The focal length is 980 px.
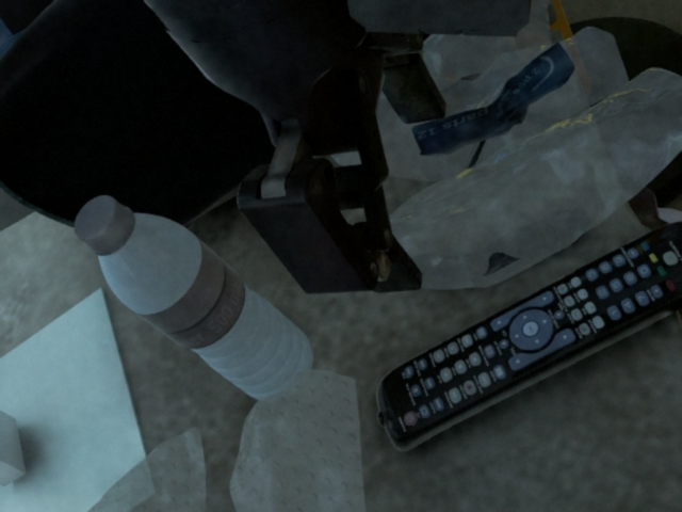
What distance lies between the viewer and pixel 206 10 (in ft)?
0.952

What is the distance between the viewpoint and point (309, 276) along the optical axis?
0.349 metres

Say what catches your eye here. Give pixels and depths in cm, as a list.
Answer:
- plastic water bottle [237,328]: 57.3 cm
- clear bag [519,223]: 58.9 cm
- black remote control [427,393]: 56.3 cm

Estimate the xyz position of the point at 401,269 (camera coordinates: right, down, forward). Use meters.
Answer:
(0.024, 0.005, 0.388)

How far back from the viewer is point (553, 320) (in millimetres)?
548

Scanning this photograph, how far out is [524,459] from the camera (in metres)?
0.546

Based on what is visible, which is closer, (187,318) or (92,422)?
(187,318)

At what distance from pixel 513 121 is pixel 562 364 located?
6.33 inches

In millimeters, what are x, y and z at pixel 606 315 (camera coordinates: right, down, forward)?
(146, 32, 537)

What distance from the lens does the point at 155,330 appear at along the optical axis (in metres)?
0.727

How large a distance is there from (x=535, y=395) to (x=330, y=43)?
314 mm

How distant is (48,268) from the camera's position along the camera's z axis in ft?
2.688

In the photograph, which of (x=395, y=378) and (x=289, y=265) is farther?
(x=395, y=378)

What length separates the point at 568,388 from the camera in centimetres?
55.4

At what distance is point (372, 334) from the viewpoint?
0.635 meters

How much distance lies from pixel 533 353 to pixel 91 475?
0.328m

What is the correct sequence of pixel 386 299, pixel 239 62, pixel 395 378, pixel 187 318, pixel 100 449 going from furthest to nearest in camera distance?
pixel 100 449, pixel 386 299, pixel 395 378, pixel 187 318, pixel 239 62

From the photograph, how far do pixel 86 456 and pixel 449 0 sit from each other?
1.765ft
